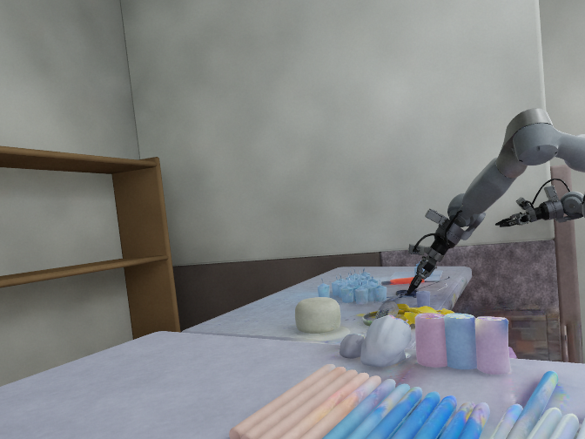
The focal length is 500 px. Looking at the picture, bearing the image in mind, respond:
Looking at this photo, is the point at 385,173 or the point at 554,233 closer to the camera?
the point at 554,233

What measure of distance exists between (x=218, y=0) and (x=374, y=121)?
1011mm

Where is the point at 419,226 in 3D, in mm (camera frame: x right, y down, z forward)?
(561, 33, 2140)

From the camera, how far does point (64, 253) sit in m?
2.338

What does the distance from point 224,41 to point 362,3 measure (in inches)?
28.25

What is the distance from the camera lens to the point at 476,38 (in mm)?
2009

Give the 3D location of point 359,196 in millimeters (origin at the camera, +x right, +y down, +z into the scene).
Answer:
(313, -104, 2257)

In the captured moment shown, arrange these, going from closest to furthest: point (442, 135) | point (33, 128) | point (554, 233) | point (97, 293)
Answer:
point (554, 233) < point (442, 135) < point (33, 128) < point (97, 293)

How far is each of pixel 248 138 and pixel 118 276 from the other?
95.5 centimetres

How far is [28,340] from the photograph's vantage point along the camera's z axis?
84.08 inches

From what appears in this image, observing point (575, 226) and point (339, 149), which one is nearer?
point (339, 149)

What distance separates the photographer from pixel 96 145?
2569mm

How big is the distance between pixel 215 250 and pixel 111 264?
571 mm

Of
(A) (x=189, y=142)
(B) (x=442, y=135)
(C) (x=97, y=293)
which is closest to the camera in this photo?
(B) (x=442, y=135)

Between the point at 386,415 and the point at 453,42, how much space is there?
6.058ft

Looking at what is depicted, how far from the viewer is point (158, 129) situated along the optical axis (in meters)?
2.739

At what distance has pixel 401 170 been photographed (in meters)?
2.166

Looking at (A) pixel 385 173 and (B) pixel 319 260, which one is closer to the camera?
(A) pixel 385 173

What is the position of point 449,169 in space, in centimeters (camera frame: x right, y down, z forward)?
(67.4, -21.4, 207.3)

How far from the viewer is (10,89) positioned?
7.262ft

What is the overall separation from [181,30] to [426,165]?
1.437m

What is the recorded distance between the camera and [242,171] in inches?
99.42

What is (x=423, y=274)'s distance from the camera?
1.454 meters
